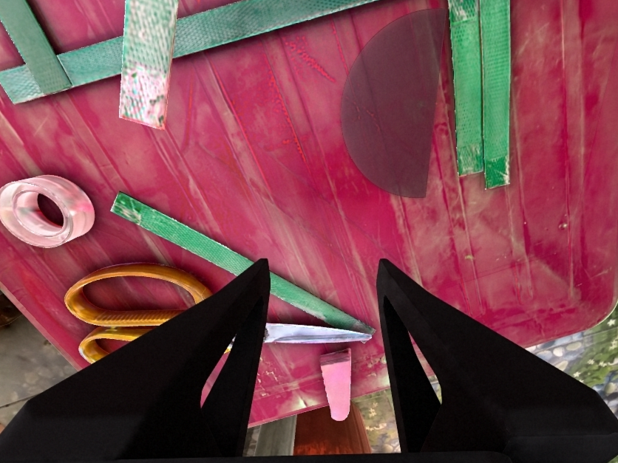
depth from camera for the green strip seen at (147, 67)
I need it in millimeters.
Approximately 102 millimeters
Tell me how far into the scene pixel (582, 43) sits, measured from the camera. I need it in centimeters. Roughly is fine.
Approximately 14 centimeters
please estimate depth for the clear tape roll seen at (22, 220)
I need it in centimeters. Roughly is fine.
Approximately 18 centimeters
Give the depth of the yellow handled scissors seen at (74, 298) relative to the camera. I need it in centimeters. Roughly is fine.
Approximately 21 centimeters
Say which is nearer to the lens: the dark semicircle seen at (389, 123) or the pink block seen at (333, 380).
The dark semicircle
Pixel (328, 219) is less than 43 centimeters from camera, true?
Yes
